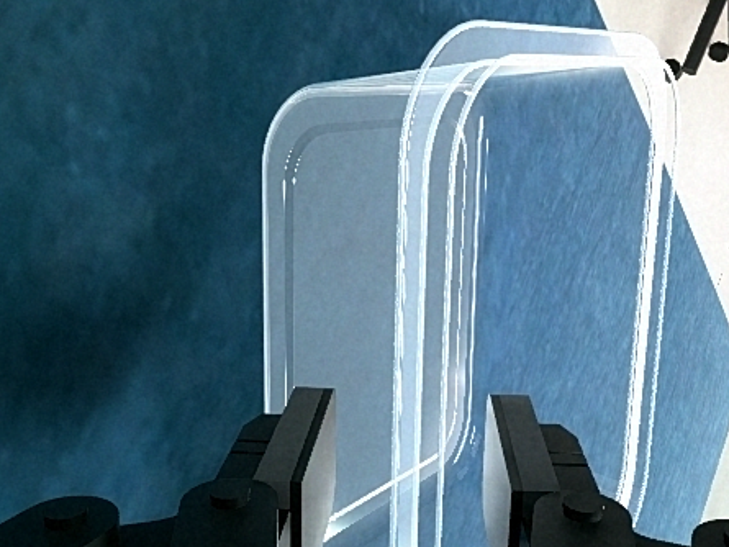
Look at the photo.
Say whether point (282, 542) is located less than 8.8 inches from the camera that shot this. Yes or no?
Yes.
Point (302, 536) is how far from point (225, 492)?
~0.6 inches.
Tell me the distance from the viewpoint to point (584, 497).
~4.4 inches.
